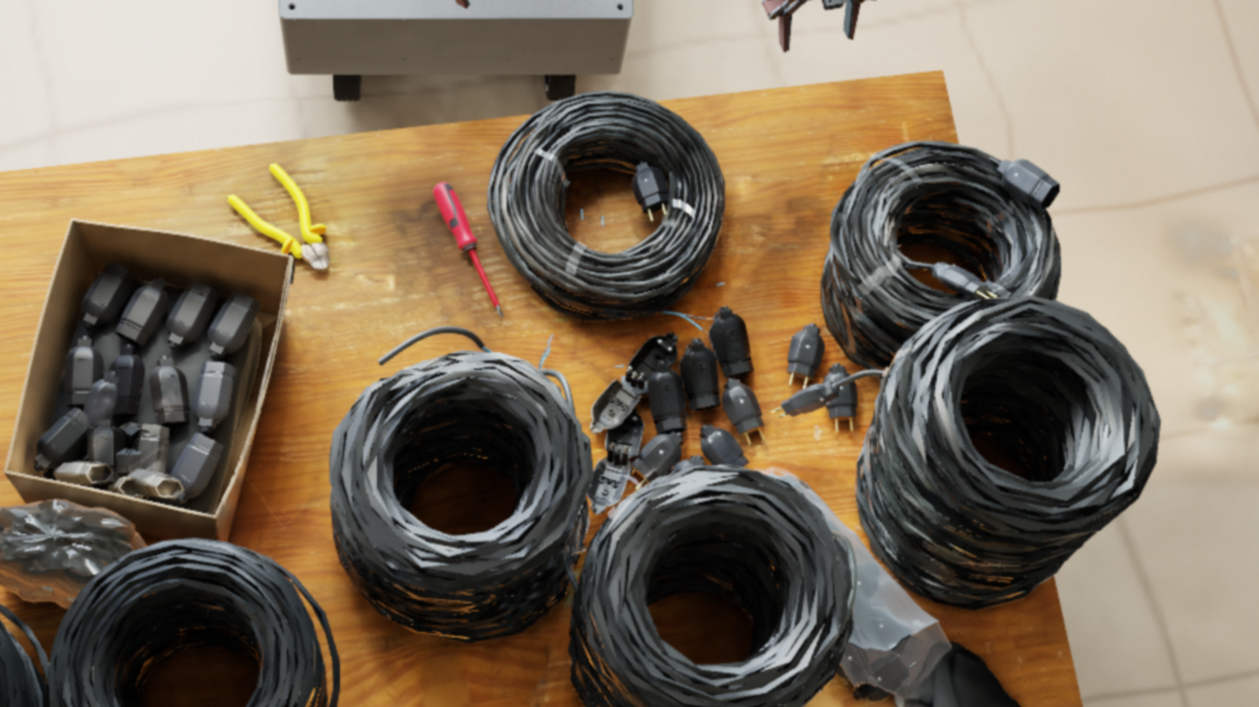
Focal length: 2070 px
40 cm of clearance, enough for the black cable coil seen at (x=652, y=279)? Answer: Yes.
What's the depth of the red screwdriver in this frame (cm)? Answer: About 269 cm.
